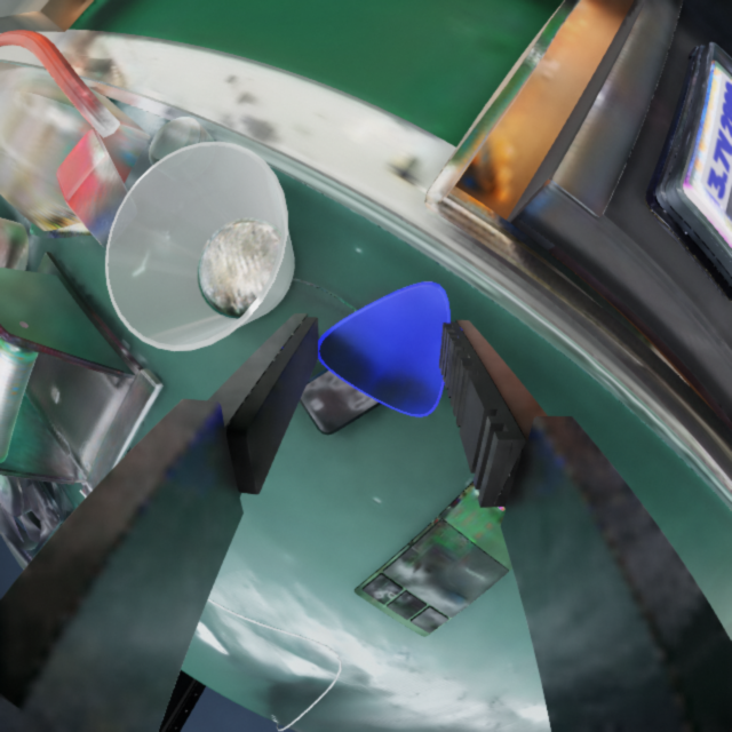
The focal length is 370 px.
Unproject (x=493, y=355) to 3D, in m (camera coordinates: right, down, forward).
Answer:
(0.026, -0.002, 0.071)

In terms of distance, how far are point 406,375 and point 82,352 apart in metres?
0.154

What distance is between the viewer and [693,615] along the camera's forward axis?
0.57 inches

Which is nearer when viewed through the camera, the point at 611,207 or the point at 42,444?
the point at 611,207

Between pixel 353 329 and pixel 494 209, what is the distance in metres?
0.100

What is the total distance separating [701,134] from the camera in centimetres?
6.7

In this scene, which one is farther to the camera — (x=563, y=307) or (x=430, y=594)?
(x=430, y=594)

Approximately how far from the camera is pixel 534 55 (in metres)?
0.104

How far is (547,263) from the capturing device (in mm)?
120

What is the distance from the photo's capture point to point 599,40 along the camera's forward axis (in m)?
0.132

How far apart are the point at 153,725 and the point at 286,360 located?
6.0 centimetres

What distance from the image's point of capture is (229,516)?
0.149 ft

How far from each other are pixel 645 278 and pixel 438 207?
0.074 metres

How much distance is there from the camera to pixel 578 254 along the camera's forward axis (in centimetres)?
11.2

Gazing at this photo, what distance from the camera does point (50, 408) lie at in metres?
0.176

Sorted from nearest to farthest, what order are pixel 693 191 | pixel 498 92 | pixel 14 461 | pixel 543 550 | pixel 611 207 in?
1. pixel 543 550
2. pixel 693 191
3. pixel 611 207
4. pixel 498 92
5. pixel 14 461

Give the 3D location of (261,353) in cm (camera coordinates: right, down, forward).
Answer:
(-2.0, -0.2, 6.9)

